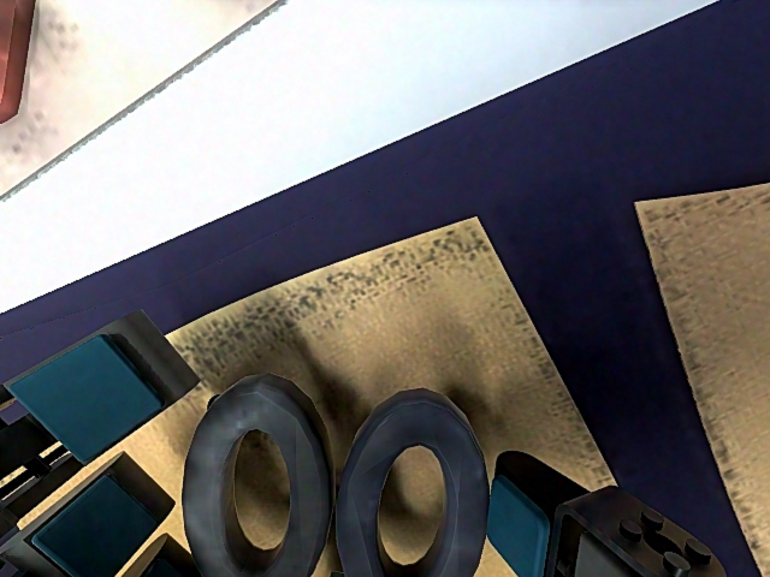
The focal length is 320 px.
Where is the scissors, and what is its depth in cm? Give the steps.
Position in the image: (202, 515)
Edges: (184, 474), (335, 474)
Size in the image = 335 − 184 = 151 px
True size ≈ 4.8 cm
Depth = focal length × true size / size in the image = 320 × 4.8 / 151 = 10.2 cm
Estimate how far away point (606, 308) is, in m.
0.123
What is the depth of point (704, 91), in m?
0.113
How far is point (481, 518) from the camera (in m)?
0.101
